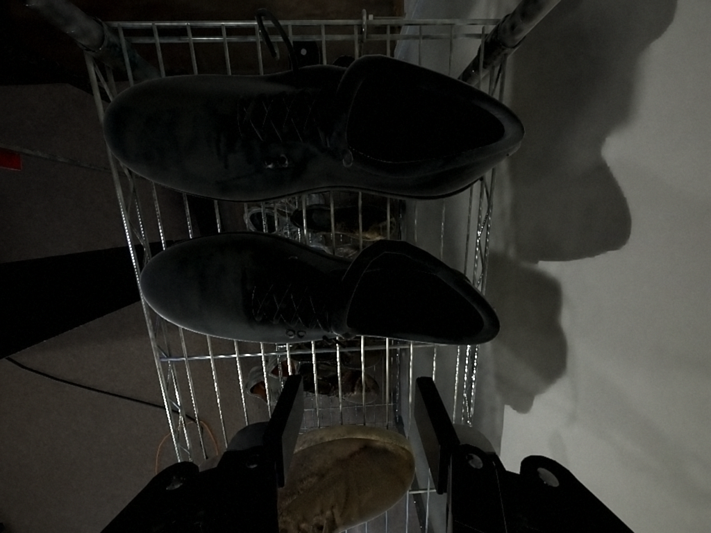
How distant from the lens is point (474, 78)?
284 millimetres

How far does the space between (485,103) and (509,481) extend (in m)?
0.183

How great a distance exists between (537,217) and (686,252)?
4.64 inches

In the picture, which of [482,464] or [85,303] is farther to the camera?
[85,303]

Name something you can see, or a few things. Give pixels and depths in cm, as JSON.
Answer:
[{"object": "black shoe", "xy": [273, 130], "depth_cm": 15.6}, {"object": "wire shoe rack", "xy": [398, 422], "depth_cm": 84.1}]

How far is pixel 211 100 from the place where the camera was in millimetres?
161

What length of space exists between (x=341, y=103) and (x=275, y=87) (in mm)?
57

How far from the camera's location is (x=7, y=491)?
0.996 meters

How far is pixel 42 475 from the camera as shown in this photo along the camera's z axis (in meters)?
0.989

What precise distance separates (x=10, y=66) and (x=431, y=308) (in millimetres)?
1313

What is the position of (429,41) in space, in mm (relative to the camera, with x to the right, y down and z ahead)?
(152, -462, 498)

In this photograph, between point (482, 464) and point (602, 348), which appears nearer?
point (482, 464)

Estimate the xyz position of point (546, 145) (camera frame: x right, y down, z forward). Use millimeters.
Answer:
(187, -119, 238)

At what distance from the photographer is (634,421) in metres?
0.178

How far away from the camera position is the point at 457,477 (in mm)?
68

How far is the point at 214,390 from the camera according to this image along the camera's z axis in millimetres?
944

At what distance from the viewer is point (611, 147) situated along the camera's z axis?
18.1 centimetres

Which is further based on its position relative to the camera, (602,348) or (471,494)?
(602,348)
